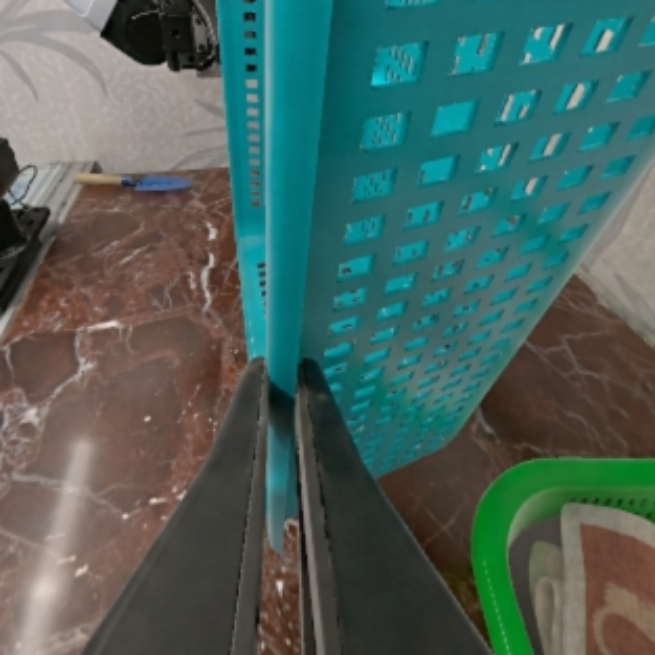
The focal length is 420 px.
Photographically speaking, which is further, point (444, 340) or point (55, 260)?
point (55, 260)

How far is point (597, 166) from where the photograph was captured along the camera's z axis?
0.099 metres

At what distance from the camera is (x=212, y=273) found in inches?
20.82

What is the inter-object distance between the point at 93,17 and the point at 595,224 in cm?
43.1

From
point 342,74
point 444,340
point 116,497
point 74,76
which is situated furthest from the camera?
point 74,76

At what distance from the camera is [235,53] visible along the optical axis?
9.38 inches

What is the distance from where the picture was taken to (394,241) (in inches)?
3.46

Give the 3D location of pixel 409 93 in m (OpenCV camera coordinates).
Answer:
(0.012, -0.037, 0.060)

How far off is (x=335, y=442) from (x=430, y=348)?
0.227 ft

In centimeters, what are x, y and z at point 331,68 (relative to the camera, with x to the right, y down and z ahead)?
(0.0, -3.6, 5.1)

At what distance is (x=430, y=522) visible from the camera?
0.366 metres

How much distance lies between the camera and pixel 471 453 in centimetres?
40.4

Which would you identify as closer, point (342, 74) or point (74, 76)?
point (342, 74)

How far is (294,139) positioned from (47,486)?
40.8 cm

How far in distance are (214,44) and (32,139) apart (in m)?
0.676

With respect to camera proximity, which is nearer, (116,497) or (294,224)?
(294,224)

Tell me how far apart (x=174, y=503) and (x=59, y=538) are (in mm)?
86

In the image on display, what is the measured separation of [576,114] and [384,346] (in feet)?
0.234

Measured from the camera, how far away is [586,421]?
434 mm

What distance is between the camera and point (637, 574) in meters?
0.259

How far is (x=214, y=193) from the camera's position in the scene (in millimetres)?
660

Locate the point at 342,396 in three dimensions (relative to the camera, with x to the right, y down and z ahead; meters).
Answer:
(0.002, 0.017, 0.140)

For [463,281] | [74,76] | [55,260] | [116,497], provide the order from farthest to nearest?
[74,76]
[55,260]
[116,497]
[463,281]
